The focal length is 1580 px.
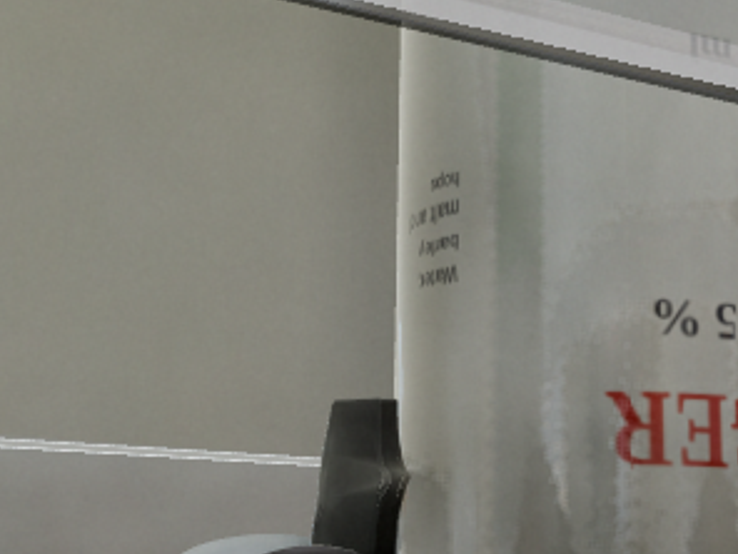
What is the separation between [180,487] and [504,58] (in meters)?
0.084

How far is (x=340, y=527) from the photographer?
136mm

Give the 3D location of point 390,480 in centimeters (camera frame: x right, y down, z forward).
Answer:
(0.2, 1.8, 14.0)

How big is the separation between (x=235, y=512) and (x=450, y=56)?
80mm

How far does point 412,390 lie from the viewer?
19.9cm

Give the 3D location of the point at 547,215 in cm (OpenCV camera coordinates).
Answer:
(2.1, -0.7, 18.8)

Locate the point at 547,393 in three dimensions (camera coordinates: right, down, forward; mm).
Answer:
(21, 13, 183)

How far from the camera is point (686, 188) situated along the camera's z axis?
187 millimetres

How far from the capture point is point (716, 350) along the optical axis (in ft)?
0.603

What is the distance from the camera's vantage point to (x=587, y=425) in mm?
181

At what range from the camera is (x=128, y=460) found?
23.2cm

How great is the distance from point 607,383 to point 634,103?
34 mm

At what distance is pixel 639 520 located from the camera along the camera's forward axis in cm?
17.8

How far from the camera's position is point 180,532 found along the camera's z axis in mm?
234

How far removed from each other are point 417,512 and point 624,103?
0.056 m

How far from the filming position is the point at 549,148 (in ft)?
0.621
